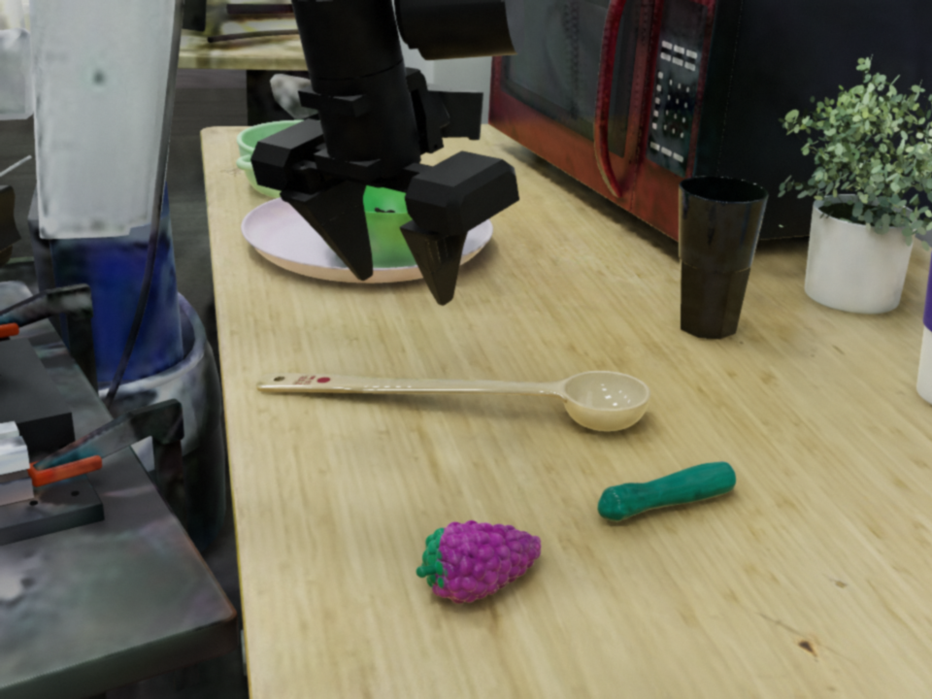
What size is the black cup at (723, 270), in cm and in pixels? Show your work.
Actual span ≈ 14.4 cm
Edge pixels: (723, 176), (723, 338)
Apparent span = 338 − 176 = 162 px
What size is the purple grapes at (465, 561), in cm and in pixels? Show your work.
Actual span ≈ 6.2 cm
Edge pixels: (422, 556), (526, 569)
Apparent span = √((526 − 422)² + (569 − 556)²) = 105 px
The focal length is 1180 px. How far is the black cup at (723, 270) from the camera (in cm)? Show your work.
Distance = focal length × actual span ÷ apparent span = 1180 × 14.4 ÷ 162 = 104.9 cm
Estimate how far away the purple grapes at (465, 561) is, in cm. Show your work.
Distance = focal length × actual span ÷ apparent span = 1180 × 6.2 ÷ 105 = 69.7 cm
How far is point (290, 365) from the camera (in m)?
0.932
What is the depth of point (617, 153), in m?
1.265
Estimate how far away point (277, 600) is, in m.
0.665
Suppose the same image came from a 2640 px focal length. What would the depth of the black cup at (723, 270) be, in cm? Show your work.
Distance = focal length × actual span ÷ apparent span = 2640 × 14.4 ÷ 162 = 234.7 cm
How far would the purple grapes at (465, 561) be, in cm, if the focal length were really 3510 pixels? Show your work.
Distance = focal length × actual span ÷ apparent span = 3510 × 6.2 ÷ 105 = 207.3 cm
